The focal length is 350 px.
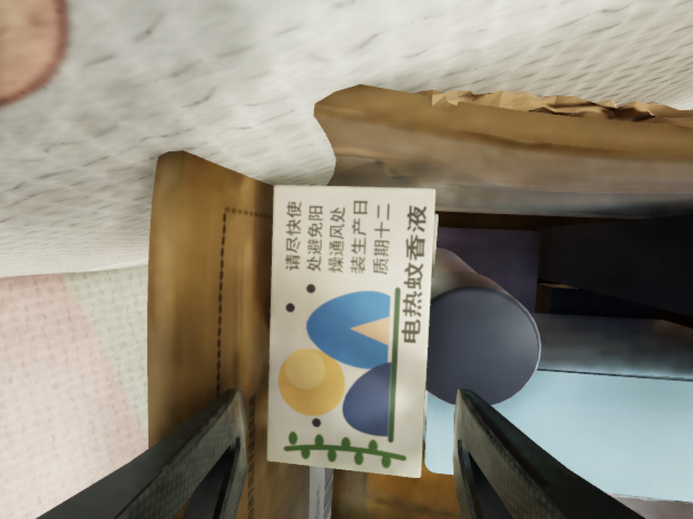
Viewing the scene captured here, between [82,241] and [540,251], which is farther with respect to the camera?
[540,251]

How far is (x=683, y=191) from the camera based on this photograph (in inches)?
3.91

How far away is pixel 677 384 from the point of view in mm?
117

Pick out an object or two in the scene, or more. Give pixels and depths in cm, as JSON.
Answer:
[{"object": "small printed box", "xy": [377, 307], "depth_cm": 9.9}]

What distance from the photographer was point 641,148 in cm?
6.3

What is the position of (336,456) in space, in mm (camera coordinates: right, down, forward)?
(-3, 59, 103)

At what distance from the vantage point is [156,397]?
0.08m

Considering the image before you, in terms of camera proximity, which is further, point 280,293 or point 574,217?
point 574,217

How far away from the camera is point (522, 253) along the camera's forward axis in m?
0.23

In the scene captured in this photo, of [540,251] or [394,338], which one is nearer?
[394,338]

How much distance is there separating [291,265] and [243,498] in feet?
0.26

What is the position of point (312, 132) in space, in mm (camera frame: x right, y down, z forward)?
(-8, -31, 85)

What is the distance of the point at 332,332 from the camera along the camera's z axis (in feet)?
0.33

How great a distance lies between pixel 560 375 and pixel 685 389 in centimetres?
3.9

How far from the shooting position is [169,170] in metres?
0.08

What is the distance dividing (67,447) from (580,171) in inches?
13.60

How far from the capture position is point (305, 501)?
6.45 inches

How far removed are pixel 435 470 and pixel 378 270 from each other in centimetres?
8.5
